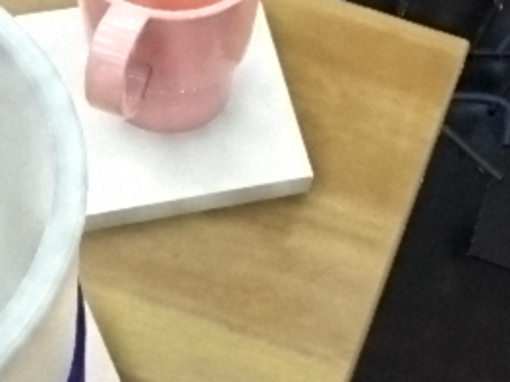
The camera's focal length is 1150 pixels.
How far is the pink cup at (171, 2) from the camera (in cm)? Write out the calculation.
Actual size ≈ 5.5 cm
Endpoints: (79, 2), (258, 2)
Size in the image = 258 − 79 = 179 px
Distance from the camera = focal length × actual size ÷ size in the image = 1150 × 5.5 ÷ 179 = 35.3 cm
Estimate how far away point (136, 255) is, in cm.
38.8
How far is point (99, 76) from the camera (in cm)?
33.8
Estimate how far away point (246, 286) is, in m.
0.39
